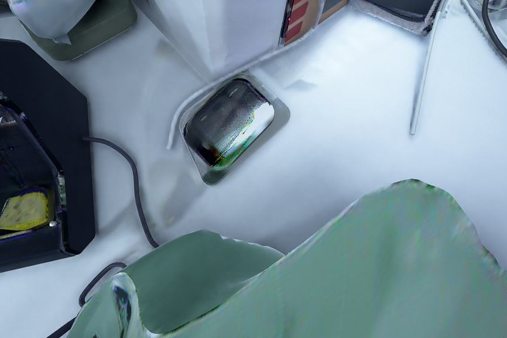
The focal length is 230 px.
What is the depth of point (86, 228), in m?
0.20
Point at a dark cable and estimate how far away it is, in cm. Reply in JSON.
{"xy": [138, 199], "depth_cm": 22.5}
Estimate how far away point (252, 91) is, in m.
0.26
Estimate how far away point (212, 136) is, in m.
0.24
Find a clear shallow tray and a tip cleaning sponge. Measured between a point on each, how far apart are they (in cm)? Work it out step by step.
Clear shallow tray: at (212, 180), depth ≈ 23.2 cm
Tip cleaning sponge: at (26, 202), depth ≈ 18.7 cm
Difference in the image plane ≈ 14.2 cm
Depth difference = 23.2 - 18.7 = 4.5 cm
Straight-line distance = sqrt(difference in the image plane^2 + depth difference^2) = sqrt(14.2^2 + 4.5^2) = 14.9 cm
